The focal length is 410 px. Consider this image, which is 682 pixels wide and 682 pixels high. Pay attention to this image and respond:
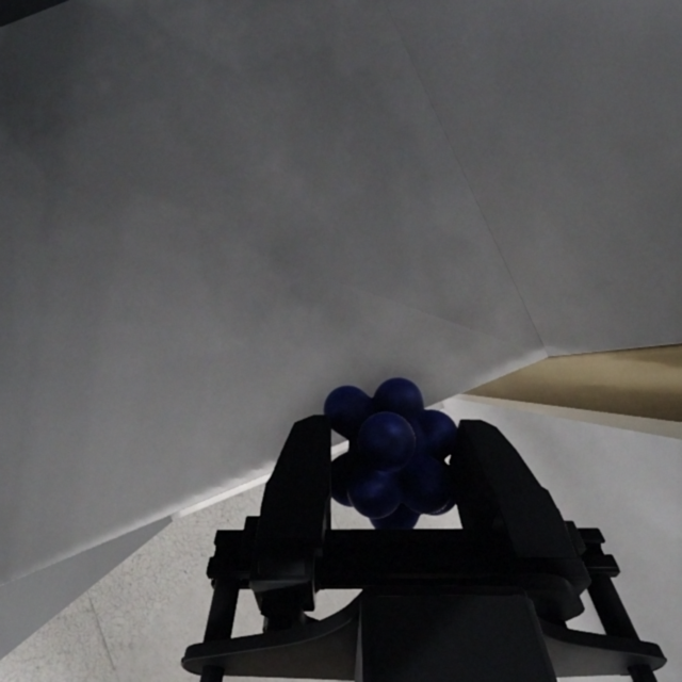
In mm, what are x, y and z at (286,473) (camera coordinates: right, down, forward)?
(-15, 35, 108)

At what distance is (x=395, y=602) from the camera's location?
65mm

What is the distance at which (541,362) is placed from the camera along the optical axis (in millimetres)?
183

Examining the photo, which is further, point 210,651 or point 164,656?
point 164,656

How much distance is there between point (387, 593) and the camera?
0.066 metres

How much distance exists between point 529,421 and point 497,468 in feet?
0.254

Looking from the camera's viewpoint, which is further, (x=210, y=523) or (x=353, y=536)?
(x=210, y=523)

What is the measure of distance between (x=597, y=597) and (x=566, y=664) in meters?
0.018

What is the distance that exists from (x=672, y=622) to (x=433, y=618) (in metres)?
0.120

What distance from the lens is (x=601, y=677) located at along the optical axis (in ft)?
0.706

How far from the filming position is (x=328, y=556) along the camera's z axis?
0.328 feet

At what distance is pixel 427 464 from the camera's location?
0.123m

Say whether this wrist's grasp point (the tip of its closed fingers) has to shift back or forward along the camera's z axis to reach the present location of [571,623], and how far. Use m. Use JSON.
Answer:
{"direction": "forward", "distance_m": 0.091}

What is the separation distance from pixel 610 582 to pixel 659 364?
6.0 centimetres

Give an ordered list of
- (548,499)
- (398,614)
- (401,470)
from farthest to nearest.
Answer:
(401,470) > (548,499) > (398,614)

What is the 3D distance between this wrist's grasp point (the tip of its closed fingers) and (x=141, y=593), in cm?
49.9

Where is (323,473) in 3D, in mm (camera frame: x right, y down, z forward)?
(-5, 35, 108)

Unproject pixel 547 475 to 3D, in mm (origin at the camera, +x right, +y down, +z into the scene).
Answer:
(92, 60, 181)

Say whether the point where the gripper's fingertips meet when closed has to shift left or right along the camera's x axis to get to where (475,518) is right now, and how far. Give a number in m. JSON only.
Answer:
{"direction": "right", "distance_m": 0.020}

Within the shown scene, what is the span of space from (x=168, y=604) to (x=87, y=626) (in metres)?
0.097

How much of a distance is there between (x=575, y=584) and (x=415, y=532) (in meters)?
0.037

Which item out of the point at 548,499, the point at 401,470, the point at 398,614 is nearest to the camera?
the point at 398,614

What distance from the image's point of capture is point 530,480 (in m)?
0.108

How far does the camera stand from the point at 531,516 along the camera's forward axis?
3.88 inches

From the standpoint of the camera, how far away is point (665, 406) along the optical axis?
120mm

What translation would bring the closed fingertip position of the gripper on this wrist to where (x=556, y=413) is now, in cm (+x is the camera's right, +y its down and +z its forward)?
(6.5, -0.2, 1.6)

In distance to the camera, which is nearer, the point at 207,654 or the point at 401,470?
the point at 207,654
